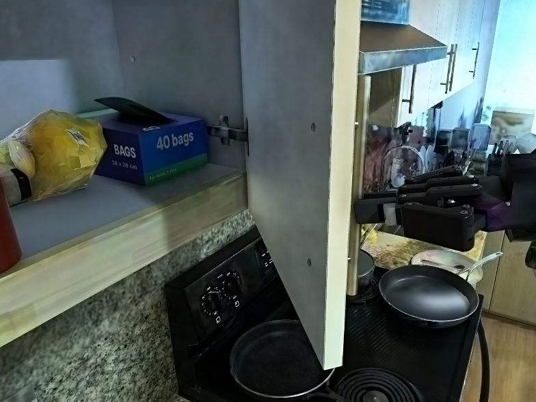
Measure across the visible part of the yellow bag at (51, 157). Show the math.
Real span ≈ 10.7 cm
Edges: (34, 117), (66, 193)
Span in the image = √((66 - 34)² + (193 - 117)²) = 82 px
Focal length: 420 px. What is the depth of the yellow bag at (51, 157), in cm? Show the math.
Distance = focal length × real span / span in the image = 420 × 10.7 / 82 = 54.8 cm
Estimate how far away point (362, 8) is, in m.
0.937
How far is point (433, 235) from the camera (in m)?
0.318
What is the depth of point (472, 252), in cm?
181.7
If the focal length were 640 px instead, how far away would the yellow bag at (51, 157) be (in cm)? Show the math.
Distance = focal length × real span / span in the image = 640 × 10.7 / 82 = 83.5 cm
